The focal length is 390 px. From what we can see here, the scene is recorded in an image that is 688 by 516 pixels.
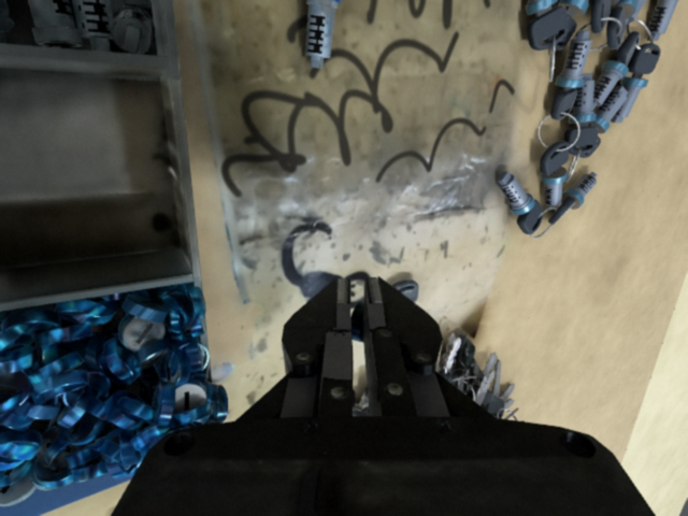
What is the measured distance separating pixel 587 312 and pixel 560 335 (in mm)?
41

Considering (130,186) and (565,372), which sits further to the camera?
(565,372)

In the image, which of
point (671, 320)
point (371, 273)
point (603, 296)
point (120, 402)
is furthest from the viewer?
point (671, 320)

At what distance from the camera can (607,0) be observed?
24.9 centimetres

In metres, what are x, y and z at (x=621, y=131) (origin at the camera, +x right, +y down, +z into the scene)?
(0.236, -0.107, 0.334)

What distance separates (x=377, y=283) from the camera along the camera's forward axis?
0.512 feet

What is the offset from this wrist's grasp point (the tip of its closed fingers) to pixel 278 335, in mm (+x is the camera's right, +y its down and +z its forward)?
(-46, 27, 84)

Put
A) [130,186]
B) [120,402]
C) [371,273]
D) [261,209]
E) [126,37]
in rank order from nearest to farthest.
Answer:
[126,37] → [120,402] → [130,186] → [261,209] → [371,273]

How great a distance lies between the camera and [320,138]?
0.705 ft

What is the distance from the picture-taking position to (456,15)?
22.6 centimetres

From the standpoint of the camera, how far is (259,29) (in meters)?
0.183

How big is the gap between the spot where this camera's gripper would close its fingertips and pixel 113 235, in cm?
11.8

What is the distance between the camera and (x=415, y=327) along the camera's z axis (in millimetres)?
127

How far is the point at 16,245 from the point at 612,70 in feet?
1.231

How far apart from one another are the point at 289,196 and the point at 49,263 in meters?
0.115

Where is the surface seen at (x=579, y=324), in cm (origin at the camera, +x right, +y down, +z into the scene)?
(24.9, 7.0, 41.6)

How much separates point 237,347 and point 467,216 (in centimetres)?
18.2

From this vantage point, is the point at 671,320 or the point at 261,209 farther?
the point at 671,320

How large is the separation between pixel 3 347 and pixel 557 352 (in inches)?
17.58

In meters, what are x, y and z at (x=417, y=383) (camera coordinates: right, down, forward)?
(0.021, 0.035, 0.110)

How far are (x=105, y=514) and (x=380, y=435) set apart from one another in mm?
253

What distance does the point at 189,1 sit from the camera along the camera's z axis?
0.167m

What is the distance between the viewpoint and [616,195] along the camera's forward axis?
0.363m

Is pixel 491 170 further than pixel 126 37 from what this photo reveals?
Yes

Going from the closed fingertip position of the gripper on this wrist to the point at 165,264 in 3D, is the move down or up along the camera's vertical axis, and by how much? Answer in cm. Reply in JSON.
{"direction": "up", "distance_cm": 1.9}

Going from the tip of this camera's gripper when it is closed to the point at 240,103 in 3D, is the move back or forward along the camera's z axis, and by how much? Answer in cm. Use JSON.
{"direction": "forward", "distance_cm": 2.7}

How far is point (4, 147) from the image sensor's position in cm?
15.4
